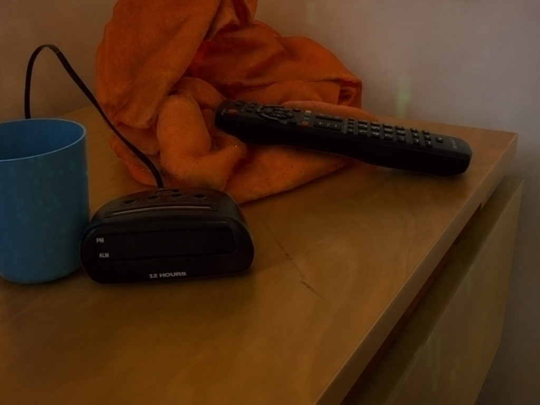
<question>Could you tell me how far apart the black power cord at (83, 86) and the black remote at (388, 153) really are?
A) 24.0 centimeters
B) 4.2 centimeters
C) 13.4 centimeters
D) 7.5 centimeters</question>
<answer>A)</answer>
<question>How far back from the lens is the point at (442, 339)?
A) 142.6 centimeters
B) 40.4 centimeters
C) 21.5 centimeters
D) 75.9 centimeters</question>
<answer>B)</answer>
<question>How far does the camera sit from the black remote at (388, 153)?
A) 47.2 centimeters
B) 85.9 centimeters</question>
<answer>A)</answer>
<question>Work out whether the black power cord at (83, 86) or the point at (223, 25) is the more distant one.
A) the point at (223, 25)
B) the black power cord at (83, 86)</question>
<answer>A)</answer>
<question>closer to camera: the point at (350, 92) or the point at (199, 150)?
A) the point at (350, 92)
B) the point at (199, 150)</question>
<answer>B)</answer>
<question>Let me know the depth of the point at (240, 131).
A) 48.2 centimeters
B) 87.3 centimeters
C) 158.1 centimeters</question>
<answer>A)</answer>
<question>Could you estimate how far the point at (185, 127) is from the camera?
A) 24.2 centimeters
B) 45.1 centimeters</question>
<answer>B)</answer>
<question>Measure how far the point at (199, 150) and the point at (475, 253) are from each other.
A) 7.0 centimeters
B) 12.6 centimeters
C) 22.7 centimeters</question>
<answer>C)</answer>
